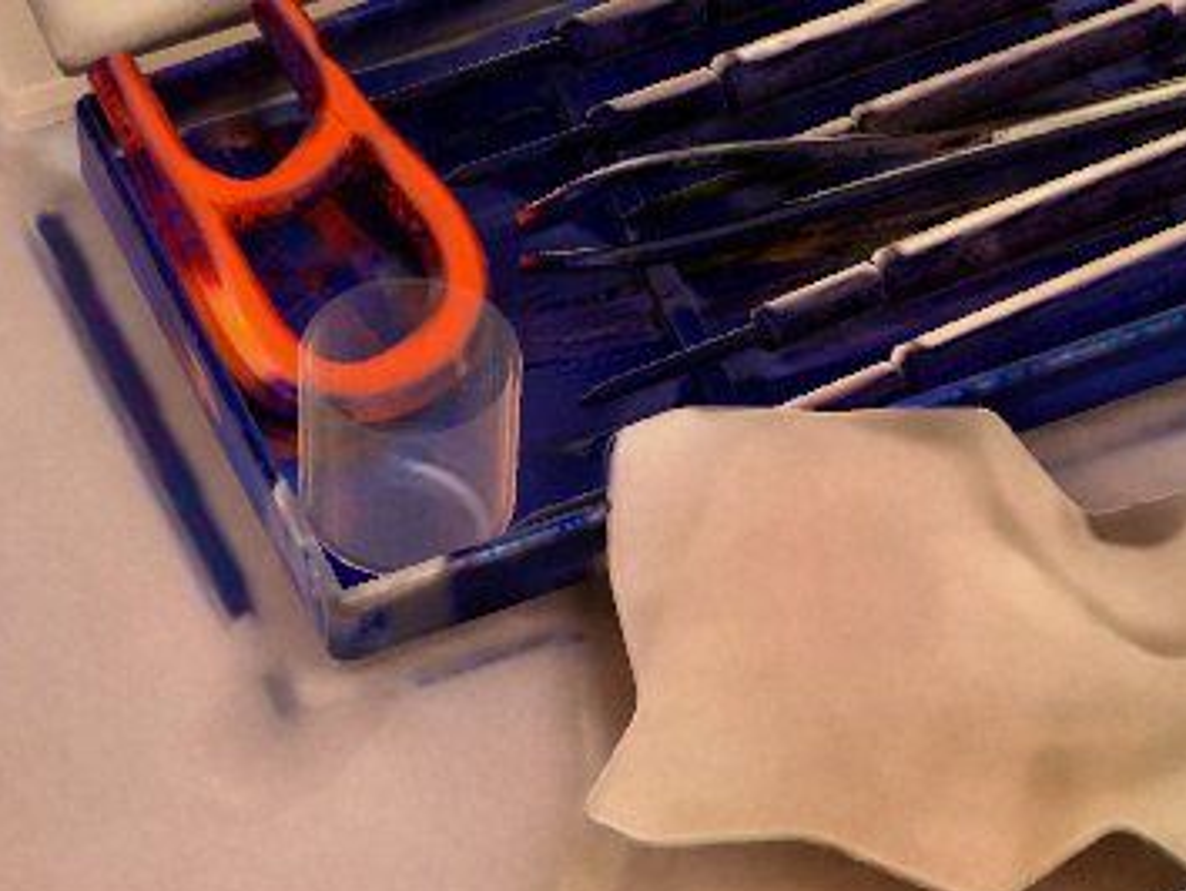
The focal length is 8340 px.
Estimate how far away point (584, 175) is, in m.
0.789
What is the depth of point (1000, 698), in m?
0.743
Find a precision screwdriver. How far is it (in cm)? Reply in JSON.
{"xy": [822, 303], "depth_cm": 77.1}
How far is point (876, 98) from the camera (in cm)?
79.5
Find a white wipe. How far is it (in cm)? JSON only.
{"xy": [872, 557], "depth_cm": 74.8}
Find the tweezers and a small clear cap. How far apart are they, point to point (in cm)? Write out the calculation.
Tweezers: pixel (1144, 102), depth ≈ 78.6 cm
Small clear cap: pixel (403, 396), depth ≈ 76.4 cm
Difference in the image plane ≈ 7.6 cm
Depth difference = 78.6 - 76.4 = 2.2 cm
Distance = sqrt(difference in the image plane^2 + depth difference^2) = sqrt(7.6^2 + 2.2^2) = 7.9 cm
